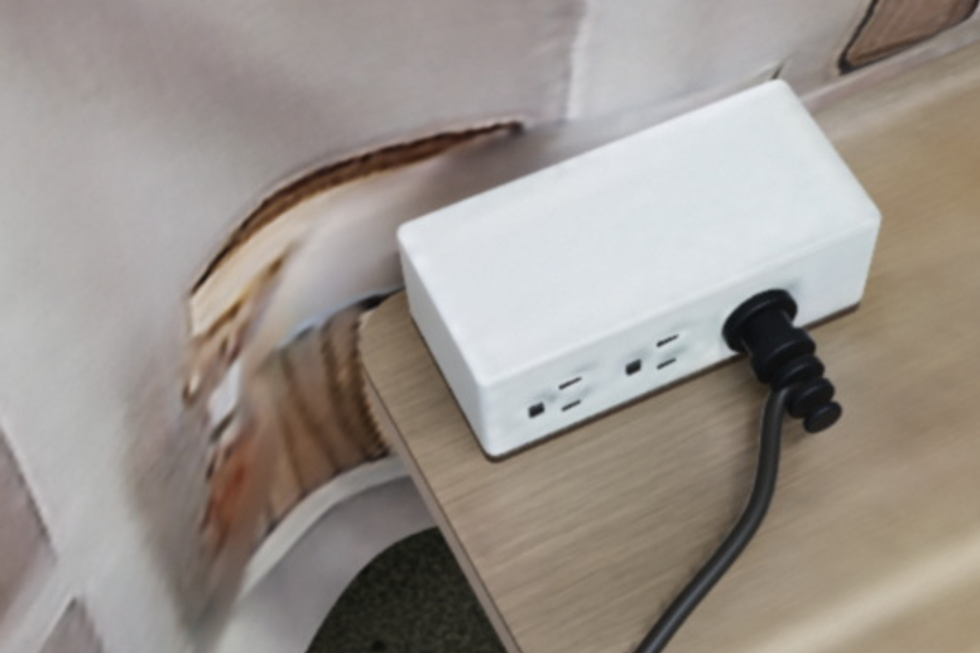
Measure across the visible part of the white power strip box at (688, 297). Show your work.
Actual span ≈ 14.0 cm
Endpoints: (448, 390), (880, 223)
Apparent span = sqrt((880 - 448)^2 + (390 - 223)^2) = 463 px
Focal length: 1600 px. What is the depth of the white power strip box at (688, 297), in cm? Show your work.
Distance = focal length * actual span / apparent span = 1600 * 14.0 / 463 = 48.4 cm
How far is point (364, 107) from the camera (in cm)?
45.5
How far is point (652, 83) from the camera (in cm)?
49.5
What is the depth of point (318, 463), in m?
0.603
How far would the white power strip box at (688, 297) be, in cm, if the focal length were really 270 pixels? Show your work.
Distance = focal length * actual span / apparent span = 270 * 14.0 / 463 = 8.2 cm
